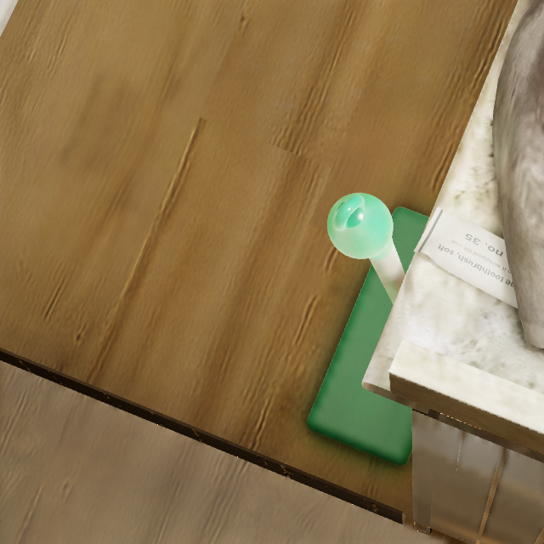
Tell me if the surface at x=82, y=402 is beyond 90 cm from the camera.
Yes.
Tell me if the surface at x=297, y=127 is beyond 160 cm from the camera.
Yes.
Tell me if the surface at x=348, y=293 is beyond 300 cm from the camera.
No.
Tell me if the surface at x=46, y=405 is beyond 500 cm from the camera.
No.
